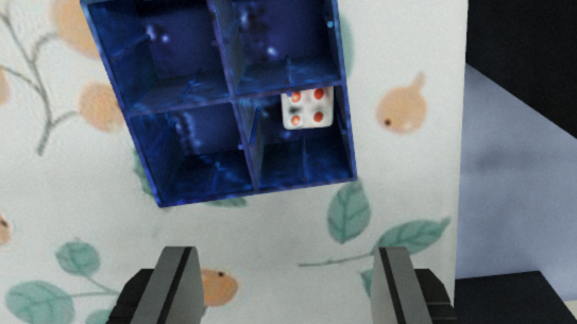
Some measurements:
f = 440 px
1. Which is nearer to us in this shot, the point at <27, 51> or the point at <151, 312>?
the point at <151, 312>
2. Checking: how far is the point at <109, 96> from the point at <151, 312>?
0.116 metres
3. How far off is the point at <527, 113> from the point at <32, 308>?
0.595 metres
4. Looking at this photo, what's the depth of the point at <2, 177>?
0.195 metres
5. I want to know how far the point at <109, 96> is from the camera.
0.179 metres
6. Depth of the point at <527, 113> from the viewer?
0.588 metres
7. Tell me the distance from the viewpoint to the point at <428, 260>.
0.215 metres
